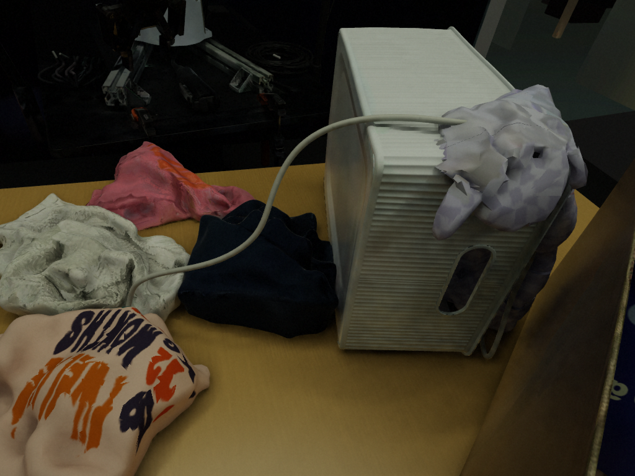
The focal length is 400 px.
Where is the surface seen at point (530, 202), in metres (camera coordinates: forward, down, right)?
(0.312, -0.027, 0.164)

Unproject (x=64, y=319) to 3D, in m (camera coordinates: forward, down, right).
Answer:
(0.427, 0.086, -0.267)

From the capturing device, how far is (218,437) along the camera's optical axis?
0.41 m

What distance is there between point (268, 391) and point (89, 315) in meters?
0.21

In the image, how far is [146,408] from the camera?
36.6 cm

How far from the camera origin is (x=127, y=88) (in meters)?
0.79

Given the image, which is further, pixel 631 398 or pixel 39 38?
pixel 39 38

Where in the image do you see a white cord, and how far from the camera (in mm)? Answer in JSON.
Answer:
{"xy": [321, 133], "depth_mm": 363}

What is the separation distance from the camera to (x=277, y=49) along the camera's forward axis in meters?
1.14

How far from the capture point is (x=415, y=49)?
506mm

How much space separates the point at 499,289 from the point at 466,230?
0.325 feet

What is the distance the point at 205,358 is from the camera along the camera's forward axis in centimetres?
47.2

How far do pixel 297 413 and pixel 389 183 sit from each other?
0.27 metres

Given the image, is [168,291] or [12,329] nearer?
[12,329]

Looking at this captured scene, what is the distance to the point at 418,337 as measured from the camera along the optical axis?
0.47 m

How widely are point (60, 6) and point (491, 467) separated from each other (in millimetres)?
1569

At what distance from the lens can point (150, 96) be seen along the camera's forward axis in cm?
84.4

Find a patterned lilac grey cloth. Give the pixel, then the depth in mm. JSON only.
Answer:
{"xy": [488, 149], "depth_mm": 301}

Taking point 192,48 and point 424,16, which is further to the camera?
point 424,16
